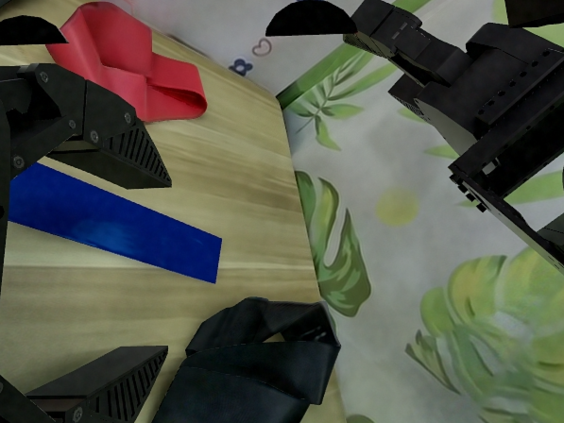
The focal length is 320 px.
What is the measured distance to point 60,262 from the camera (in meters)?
0.23

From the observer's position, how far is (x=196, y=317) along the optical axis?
0.952 ft

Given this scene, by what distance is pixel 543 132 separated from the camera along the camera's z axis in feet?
0.55

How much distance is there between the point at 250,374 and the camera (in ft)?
0.92

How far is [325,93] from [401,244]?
0.27 meters

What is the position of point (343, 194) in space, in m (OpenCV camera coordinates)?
(0.079, -0.023, 0.417)

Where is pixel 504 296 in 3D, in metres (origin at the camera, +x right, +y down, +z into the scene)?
(0.200, 0.077, 0.288)

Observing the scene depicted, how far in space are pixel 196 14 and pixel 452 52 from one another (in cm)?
31.4

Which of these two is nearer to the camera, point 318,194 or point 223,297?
point 223,297

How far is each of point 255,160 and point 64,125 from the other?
0.33 m

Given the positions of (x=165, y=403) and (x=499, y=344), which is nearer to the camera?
(x=165, y=403)

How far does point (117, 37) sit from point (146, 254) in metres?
0.22

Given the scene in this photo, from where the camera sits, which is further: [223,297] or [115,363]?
[223,297]

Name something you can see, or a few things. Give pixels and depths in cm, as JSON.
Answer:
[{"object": "black resistance band", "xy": [288, 380], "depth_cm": 29.5}, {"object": "blue resistance band", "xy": [38, 185], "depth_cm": 24.0}]

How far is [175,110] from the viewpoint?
363 mm

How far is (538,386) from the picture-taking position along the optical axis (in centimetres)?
25.5

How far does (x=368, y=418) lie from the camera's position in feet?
1.14

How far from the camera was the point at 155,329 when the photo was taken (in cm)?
26.1
